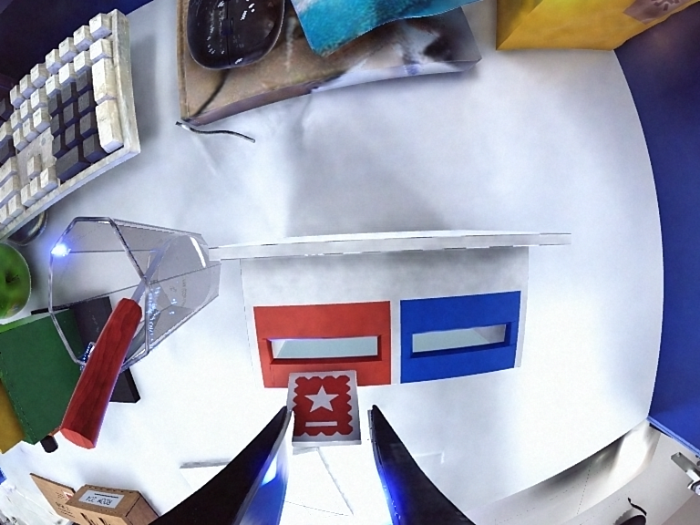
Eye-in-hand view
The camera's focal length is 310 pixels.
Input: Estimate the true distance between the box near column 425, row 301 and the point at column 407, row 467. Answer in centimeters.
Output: Roughly 7.0 cm
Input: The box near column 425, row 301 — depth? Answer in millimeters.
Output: Roughly 125 mm
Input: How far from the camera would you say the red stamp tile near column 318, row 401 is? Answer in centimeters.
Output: Roughly 10.4 cm
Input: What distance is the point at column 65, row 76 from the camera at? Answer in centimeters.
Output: Roughly 14.3 cm
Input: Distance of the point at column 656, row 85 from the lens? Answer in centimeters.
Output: Roughly 16.6 cm
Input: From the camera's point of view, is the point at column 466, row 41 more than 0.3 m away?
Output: No
